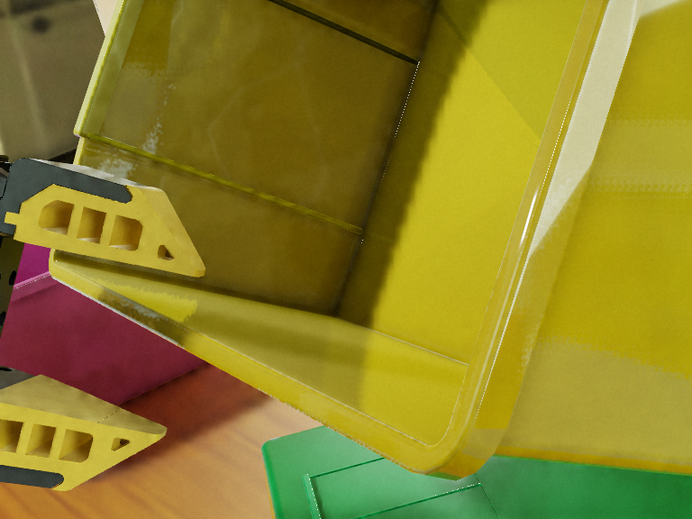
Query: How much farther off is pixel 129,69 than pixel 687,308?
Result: 233 mm.
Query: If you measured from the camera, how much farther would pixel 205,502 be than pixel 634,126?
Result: 553 mm.
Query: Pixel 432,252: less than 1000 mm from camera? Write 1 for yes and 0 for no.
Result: 1
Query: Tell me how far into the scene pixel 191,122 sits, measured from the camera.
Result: 519 mm.
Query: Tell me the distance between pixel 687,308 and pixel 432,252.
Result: 233 mm.
